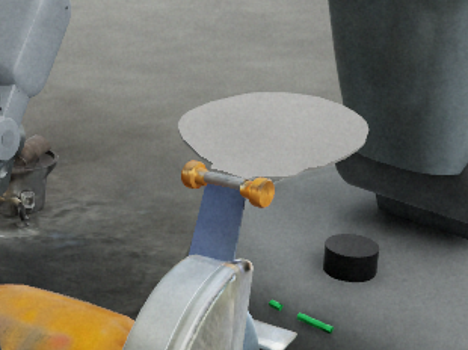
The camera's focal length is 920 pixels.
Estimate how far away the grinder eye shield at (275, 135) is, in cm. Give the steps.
True span ~ 12.8 cm
Opposite edges: (183, 139), (368, 131)
Apparent span = sqrt((368 - 183)**2 + (139 - 131)**2) = 185 px
Distance from the camera = focal length * true span / apparent span = 920 * 12.8 / 185 = 63.7 cm
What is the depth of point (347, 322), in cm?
94.5
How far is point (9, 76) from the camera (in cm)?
116.4
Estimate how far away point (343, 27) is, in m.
0.998
